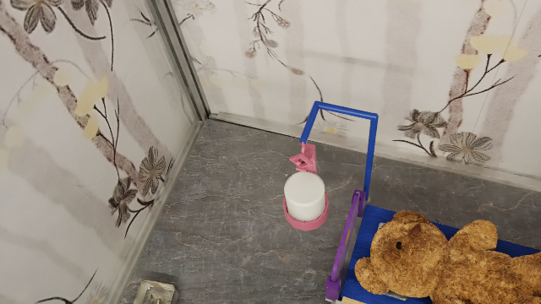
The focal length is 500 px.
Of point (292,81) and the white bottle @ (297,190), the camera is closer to the white bottle @ (297,190).
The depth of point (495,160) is 102.0 centimeters.
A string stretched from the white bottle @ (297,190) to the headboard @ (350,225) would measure 11.0 centimeters.
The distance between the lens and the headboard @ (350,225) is 81.1 centimeters.
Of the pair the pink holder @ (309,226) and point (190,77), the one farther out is point (190,77).
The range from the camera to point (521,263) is 74.9 centimeters.
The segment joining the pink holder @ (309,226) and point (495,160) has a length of 45.7 centimeters.
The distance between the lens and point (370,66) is 92.1 centimeters.
